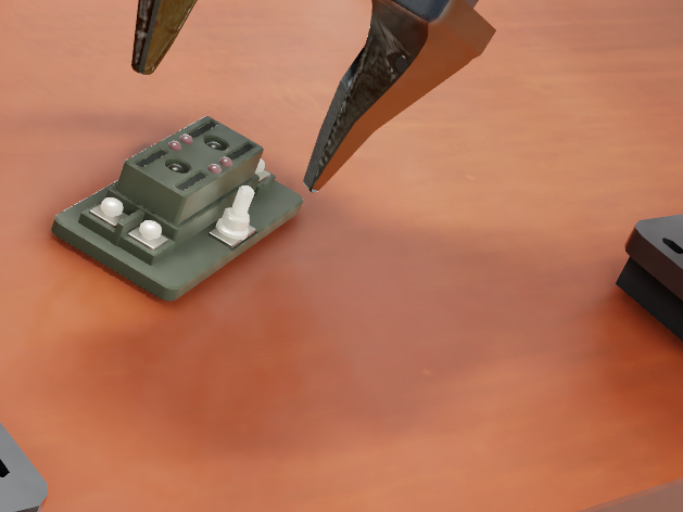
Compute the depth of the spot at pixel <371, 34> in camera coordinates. 56.5cm
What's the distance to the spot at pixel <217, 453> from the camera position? 52.5cm
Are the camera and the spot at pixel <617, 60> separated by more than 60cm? Yes
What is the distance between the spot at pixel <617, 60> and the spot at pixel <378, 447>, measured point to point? 40.7cm
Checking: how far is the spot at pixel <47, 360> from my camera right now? 53.3cm
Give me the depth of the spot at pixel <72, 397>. 52.3cm
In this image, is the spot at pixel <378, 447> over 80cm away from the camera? No
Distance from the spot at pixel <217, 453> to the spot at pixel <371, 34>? 14.0cm
